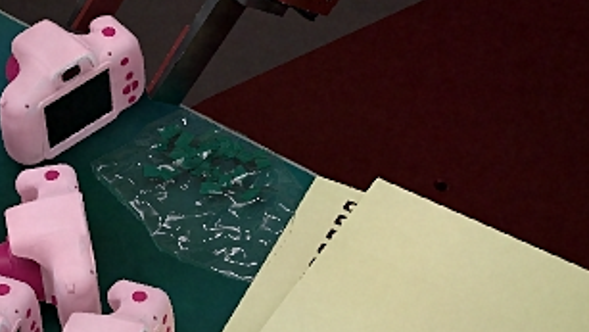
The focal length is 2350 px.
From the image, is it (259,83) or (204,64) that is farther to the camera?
(259,83)

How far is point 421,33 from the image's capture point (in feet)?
6.154

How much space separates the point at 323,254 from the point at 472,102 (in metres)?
0.656

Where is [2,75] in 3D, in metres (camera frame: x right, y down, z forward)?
(-0.158, -0.049, 1.280)

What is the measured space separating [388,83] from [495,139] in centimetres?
10.0

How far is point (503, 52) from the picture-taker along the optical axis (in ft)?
6.104

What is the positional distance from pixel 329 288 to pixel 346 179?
1.989 ft

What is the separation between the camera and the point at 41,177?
3.817 ft

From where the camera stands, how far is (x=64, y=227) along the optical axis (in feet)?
3.708

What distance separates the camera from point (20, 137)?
1.212m

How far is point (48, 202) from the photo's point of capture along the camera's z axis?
1.140 m

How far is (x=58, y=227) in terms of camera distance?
1.130 metres

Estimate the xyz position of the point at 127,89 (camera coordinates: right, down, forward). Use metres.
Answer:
(-0.088, -0.041, 1.246)

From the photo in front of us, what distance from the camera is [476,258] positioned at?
1.186 meters

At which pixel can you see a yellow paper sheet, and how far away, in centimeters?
(438, 329), 115.7 centimeters

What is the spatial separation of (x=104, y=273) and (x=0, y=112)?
99 millimetres
